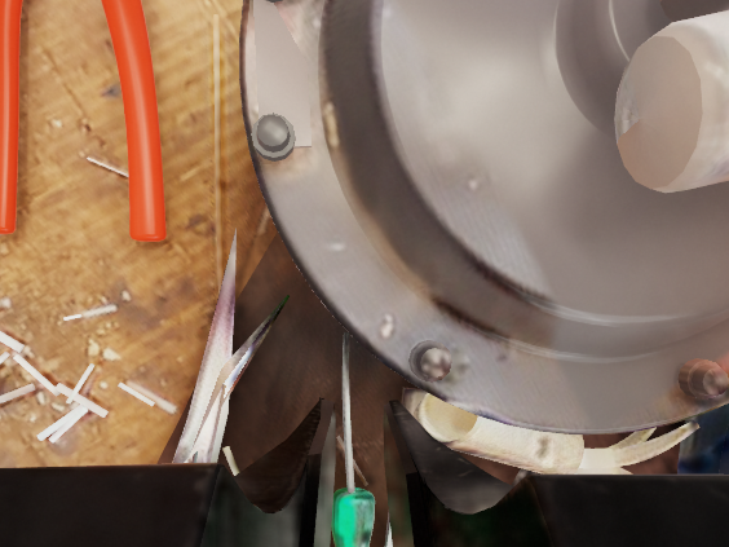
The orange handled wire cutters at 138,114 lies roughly 0.12 metres from the fingertips.
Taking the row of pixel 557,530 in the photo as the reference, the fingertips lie above it.
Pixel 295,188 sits 0.06 metres from the gripper's fingertips.
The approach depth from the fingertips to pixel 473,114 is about 0.02 metres.
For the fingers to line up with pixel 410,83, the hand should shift 0.01 metres to the right.
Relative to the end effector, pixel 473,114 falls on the right.
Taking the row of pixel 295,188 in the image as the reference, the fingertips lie below it.
